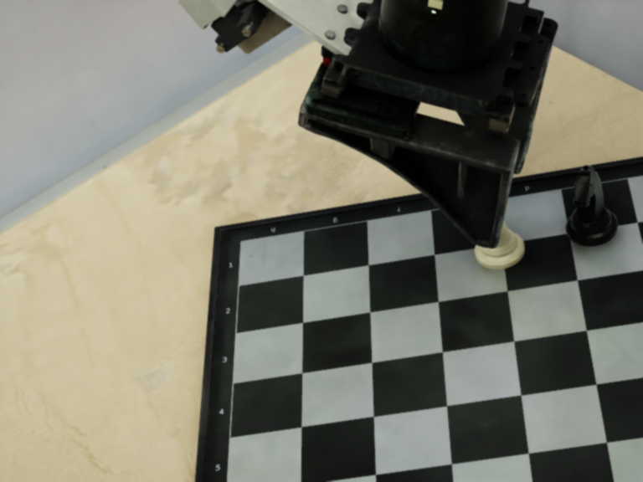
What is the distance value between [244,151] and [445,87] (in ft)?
0.900

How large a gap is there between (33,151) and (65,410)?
8.80 inches

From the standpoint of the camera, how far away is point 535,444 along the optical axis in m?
0.706

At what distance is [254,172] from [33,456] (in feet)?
0.759

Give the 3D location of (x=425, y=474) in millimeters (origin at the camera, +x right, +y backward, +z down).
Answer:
(48, -707, 107)

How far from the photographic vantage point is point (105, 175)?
965 millimetres

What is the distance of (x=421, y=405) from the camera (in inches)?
29.06

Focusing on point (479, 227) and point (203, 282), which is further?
point (203, 282)

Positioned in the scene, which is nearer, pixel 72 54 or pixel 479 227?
pixel 479 227

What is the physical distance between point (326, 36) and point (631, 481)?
244 millimetres

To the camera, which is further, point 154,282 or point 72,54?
point 72,54

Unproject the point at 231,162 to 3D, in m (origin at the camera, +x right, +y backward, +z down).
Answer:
(-0.055, -0.947, -0.048)

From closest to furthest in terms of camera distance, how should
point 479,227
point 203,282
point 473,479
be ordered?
point 473,479 < point 479,227 < point 203,282

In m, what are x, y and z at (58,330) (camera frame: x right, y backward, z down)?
(-0.148, -0.867, 0.051)

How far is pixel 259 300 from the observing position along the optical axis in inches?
32.16

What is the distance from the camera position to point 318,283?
0.817m

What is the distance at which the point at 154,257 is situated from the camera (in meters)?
0.896

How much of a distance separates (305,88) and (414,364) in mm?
284

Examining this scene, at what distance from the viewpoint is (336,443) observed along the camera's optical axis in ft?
2.401

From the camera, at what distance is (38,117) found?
972 mm

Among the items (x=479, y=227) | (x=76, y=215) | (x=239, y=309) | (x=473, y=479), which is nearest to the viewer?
(x=473, y=479)

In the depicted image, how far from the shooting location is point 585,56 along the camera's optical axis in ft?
3.294

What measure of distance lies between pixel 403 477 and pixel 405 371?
6.6 cm
